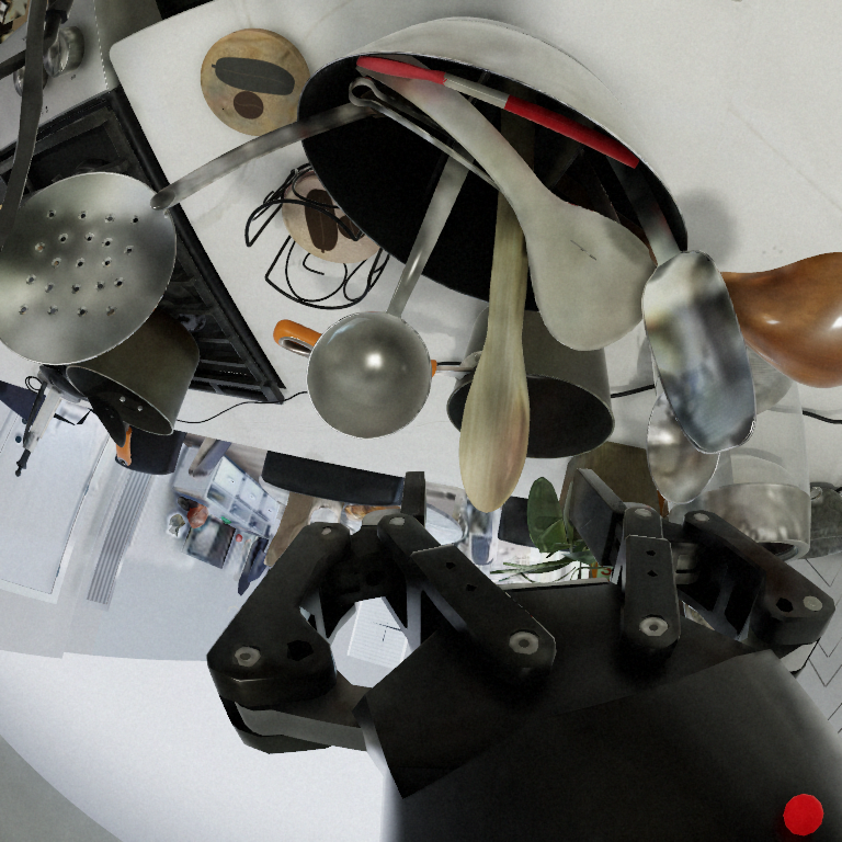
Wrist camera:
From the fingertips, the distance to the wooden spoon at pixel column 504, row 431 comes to 7 cm.
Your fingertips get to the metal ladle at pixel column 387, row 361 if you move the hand 5 cm left, 3 cm up and 11 cm forward.
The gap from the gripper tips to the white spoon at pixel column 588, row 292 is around 12 cm.
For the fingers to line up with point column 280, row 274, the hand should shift 19 cm left.
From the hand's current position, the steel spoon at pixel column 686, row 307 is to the right.
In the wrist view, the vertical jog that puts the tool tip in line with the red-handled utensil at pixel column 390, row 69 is 18 cm up.
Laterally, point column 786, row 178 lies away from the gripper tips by 26 cm right.
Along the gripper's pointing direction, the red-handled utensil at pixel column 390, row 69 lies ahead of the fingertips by 3 cm.
